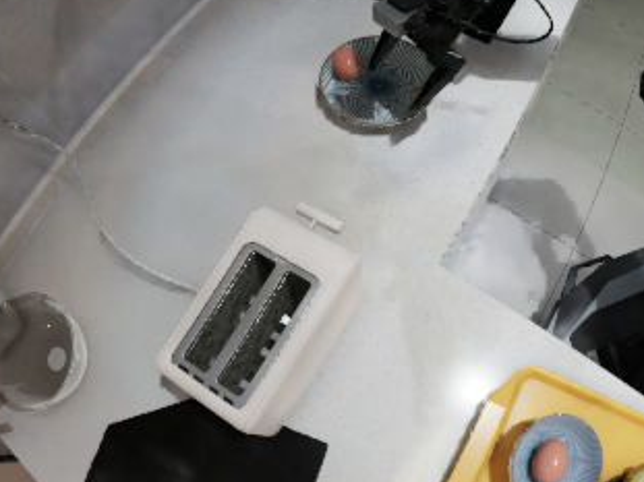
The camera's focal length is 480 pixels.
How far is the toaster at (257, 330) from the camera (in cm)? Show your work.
Physical size ~ 22.7 cm
Edges: (208, 407), (332, 217)
Apparent size = sqrt((332 - 208)**2 + (407 - 217)**2) = 227 px
Distance = focal length * physical size / apparent size = 480 * 22.7 / 227 = 48.0 cm
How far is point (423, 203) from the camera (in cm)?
63.6
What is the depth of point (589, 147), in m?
1.462
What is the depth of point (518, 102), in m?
0.656
